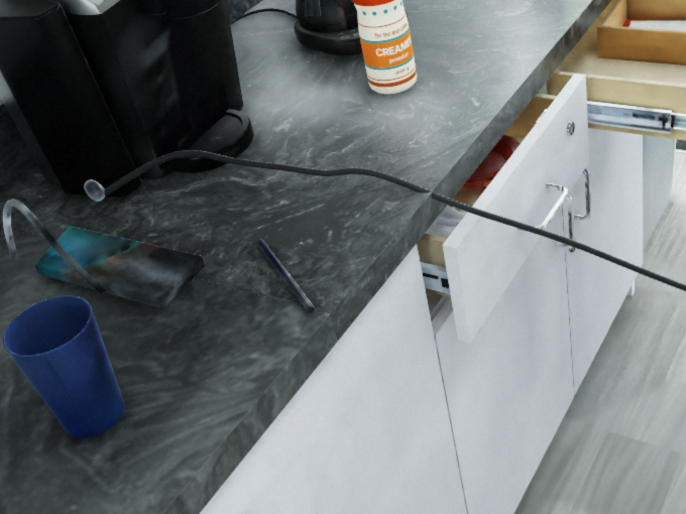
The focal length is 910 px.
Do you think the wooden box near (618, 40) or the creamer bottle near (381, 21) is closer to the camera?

The creamer bottle

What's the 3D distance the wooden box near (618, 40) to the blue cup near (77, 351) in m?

1.11 metres

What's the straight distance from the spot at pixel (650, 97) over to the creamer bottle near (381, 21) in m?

0.43 metres

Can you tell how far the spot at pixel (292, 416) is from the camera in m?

0.94 metres

